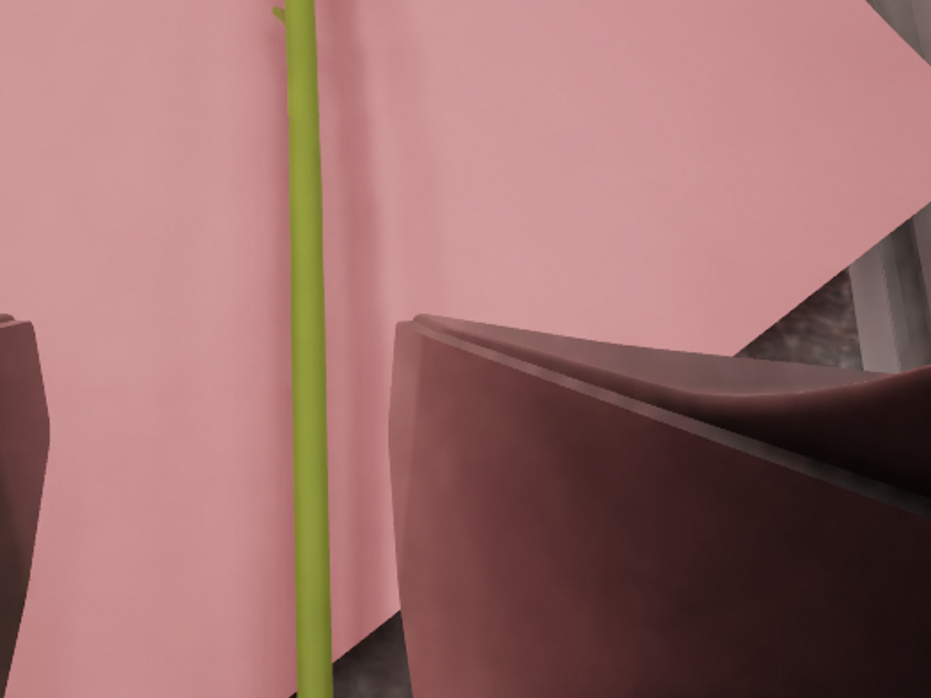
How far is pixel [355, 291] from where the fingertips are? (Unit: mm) 132 mm.
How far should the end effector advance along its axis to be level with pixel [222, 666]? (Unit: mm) 42 mm.
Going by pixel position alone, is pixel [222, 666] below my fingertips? Yes.
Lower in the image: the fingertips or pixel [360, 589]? Pixel [360, 589].
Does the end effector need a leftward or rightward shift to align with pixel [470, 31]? Right.
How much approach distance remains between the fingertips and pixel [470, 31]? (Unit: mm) 148 mm.
